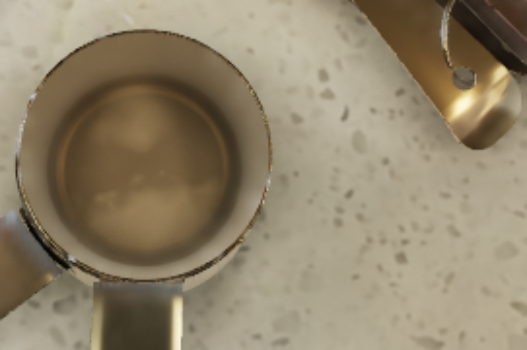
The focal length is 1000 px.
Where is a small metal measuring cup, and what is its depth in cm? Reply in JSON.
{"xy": [115, 137], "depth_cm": 24.0}
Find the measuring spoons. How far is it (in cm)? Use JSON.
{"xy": [438, 20], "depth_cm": 25.0}
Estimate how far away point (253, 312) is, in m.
0.238
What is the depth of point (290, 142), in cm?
25.1
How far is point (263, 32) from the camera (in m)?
0.259
